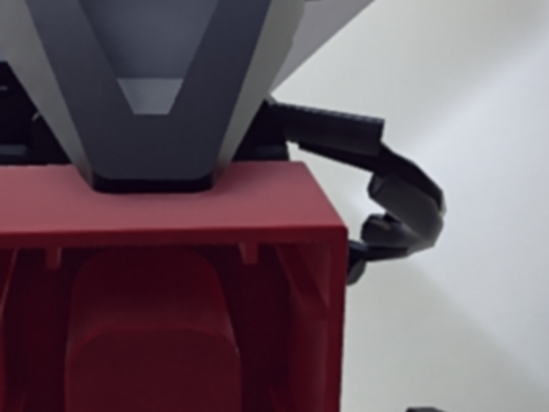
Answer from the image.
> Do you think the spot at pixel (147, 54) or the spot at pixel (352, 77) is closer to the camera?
The spot at pixel (147, 54)
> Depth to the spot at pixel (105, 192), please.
8.8 cm
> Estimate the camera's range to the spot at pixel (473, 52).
73.6 cm
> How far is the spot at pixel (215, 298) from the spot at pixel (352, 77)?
82.0 cm
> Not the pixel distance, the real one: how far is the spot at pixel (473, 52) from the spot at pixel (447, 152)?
11.3 cm
